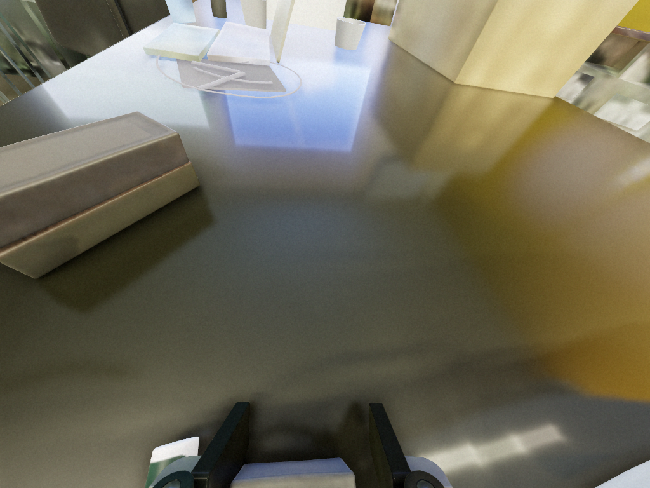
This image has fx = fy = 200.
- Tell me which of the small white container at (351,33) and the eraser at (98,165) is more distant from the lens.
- That's the small white container.
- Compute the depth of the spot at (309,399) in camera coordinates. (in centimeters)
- Roughly 11 cm from the viewpoint.
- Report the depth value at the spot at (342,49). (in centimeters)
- I'd say 64 cm.
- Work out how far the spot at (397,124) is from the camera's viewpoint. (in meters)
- Roughly 0.36 m.
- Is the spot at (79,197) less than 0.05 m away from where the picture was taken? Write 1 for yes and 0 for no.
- 0
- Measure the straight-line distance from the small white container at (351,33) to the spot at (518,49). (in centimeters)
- Best guess: 46 cm.
